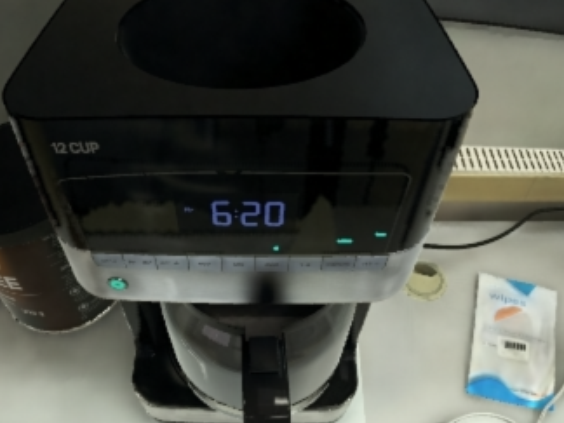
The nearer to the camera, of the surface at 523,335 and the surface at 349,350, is the surface at 349,350.
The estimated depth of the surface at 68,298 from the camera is 17.9 inches.
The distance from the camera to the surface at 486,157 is 27.0 inches.
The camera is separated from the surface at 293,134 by 7.1 inches.
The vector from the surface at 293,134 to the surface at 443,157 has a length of 2.5 inches.
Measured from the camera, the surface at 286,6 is 10.7 inches away.
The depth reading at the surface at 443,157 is 7.7 inches.
